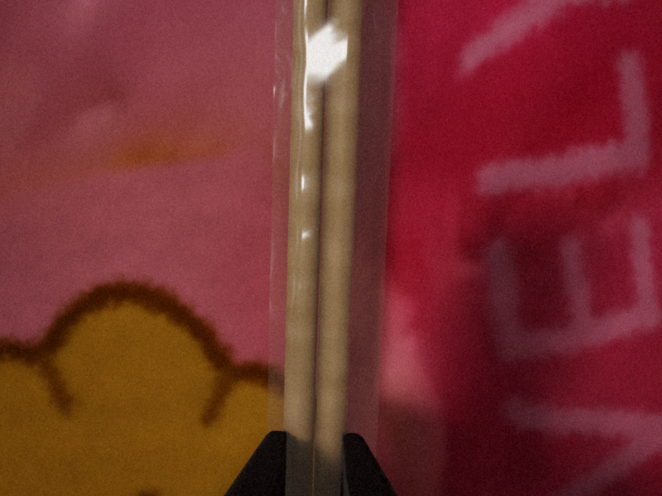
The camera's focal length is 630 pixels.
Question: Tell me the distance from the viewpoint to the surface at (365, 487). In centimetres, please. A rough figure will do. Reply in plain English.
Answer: 8 cm, roughly.

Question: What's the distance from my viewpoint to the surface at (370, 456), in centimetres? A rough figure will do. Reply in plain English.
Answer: Roughly 9 cm from the viewpoint.

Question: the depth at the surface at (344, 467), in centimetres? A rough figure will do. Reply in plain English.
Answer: 9 cm from the camera.

